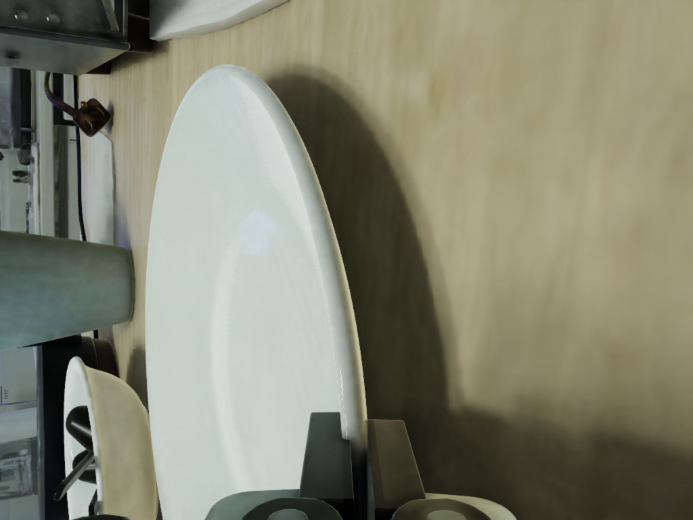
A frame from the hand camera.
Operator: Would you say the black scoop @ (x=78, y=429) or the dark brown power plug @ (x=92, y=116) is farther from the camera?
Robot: The dark brown power plug
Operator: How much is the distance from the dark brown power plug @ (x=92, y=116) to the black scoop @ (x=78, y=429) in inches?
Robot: ~9.8 inches
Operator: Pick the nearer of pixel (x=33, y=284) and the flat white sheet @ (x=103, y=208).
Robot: Pixel (x=33, y=284)
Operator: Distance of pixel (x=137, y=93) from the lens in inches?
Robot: ~14.1 inches
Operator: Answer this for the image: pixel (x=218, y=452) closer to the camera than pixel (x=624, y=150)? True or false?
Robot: False
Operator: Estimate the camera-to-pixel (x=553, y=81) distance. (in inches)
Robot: ~3.2 inches
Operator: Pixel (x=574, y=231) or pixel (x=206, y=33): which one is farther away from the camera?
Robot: Pixel (x=206, y=33)
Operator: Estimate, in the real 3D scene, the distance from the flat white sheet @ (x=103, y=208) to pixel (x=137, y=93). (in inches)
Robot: ~6.9 inches
